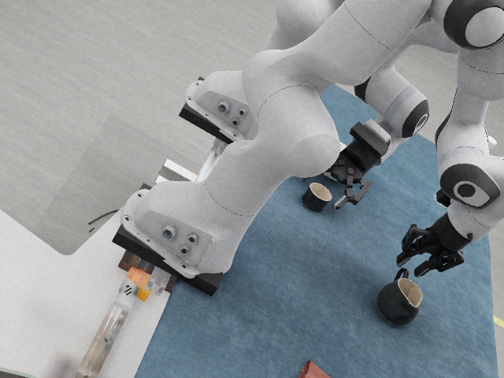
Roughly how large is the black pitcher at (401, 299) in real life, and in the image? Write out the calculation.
Real size ≈ 9.8 cm
Edges: (384, 317), (416, 284)
Apparent size = √((416 - 384)² + (317 - 284)²) = 46 px
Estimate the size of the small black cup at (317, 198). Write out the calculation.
Real size ≈ 5.6 cm
Edges: (306, 189), (326, 205)
Apparent size = √((326 - 306)² + (205 - 189)²) = 26 px
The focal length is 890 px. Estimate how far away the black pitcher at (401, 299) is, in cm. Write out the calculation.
Depth = focal length × real size / apparent size = 890 × 9.8 / 46 = 189.6 cm
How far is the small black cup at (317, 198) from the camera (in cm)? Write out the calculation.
Depth = focal length × real size / apparent size = 890 × 5.6 / 26 = 191.7 cm
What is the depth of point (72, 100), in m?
3.153
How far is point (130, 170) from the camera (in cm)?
301.9
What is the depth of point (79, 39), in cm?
347.7
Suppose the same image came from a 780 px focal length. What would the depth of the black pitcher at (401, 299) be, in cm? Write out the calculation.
Depth = focal length × real size / apparent size = 780 × 9.8 / 46 = 166.2 cm
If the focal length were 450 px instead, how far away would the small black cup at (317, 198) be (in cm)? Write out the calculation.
Depth = focal length × real size / apparent size = 450 × 5.6 / 26 = 96.9 cm
